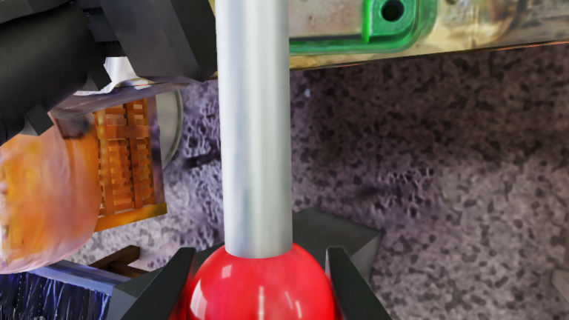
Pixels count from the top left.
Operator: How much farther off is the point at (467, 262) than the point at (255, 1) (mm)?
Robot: 791 mm.
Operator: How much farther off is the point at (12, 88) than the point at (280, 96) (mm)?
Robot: 129 mm.
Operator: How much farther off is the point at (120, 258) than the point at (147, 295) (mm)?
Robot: 979 mm.
